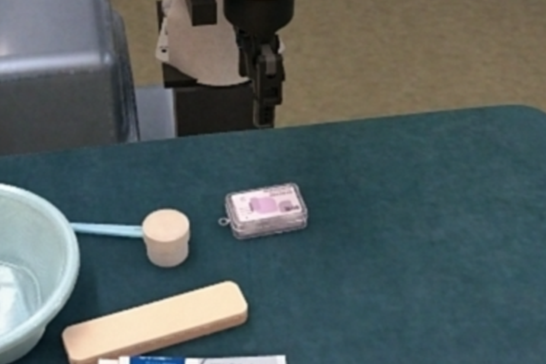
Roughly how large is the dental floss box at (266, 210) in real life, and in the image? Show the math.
Real size ≈ 10.6 cm
Endpoints: (220, 219), (304, 204)
Size in pixels = √((304 - 220)² + (219 - 204)²) = 85 px
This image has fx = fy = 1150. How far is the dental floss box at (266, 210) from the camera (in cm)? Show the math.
Distance from the camera = focal length × real size / size in pixels = 1150 × 10.6 / 85 = 143.4 cm
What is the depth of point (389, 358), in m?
1.252
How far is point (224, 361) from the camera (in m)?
1.221
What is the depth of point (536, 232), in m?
1.406
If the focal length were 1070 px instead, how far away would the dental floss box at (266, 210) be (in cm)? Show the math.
Distance from the camera = focal length × real size / size in pixels = 1070 × 10.6 / 85 = 133.4 cm
